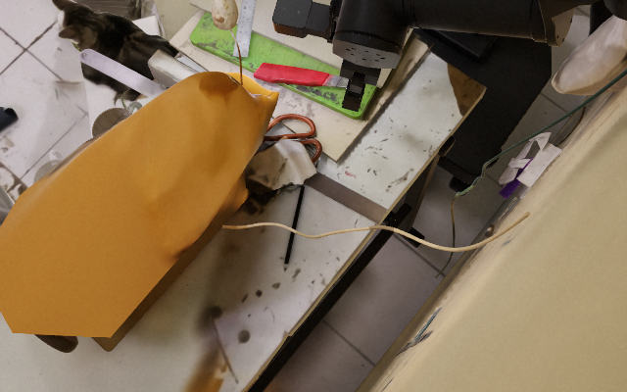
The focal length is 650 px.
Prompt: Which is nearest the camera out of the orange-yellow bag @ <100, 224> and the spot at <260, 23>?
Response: orange-yellow bag @ <100, 224>

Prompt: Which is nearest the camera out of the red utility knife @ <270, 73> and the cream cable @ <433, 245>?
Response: cream cable

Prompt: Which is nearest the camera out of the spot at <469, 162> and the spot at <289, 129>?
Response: spot at <289, 129>

